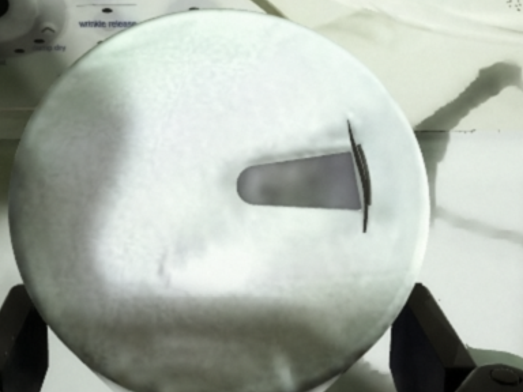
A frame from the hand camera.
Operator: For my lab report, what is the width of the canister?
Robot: 8.4 centimeters
